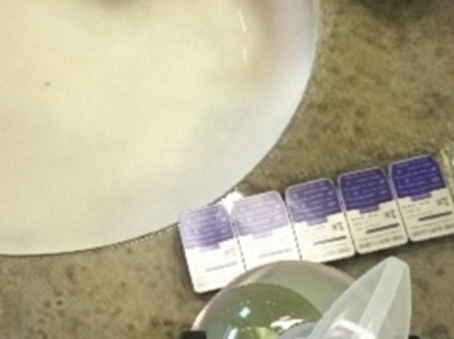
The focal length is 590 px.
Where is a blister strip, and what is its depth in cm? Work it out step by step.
Position in the image: (394, 216)
Endpoints: (185, 253), (448, 191)
Size in the image = √((448 − 185)² + (253 − 191)²) = 270 px
Actual size ≈ 14.7 cm
Depth = focal length × actual size / size in the image = 590 × 14.7 / 270 = 32.1 cm
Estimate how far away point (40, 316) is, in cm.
31.0
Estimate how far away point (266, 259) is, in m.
0.313
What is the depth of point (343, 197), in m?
0.320
